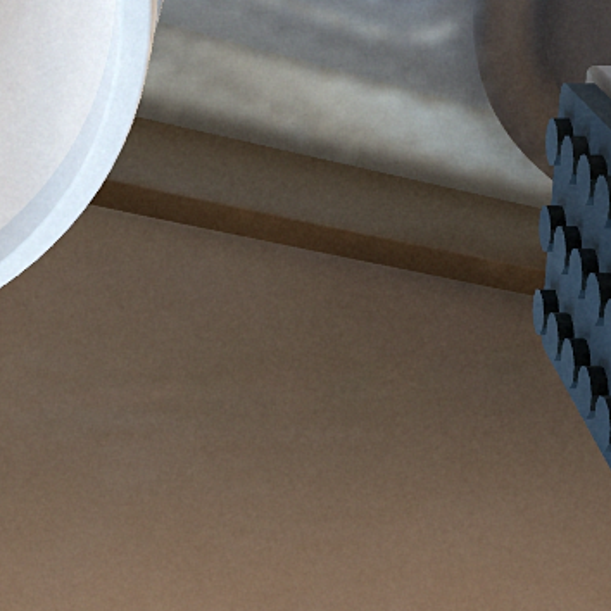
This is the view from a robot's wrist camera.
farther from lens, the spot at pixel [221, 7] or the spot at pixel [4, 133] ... spot at pixel [221, 7]
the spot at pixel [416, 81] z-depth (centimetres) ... 47.0
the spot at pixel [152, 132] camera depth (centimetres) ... 46.9
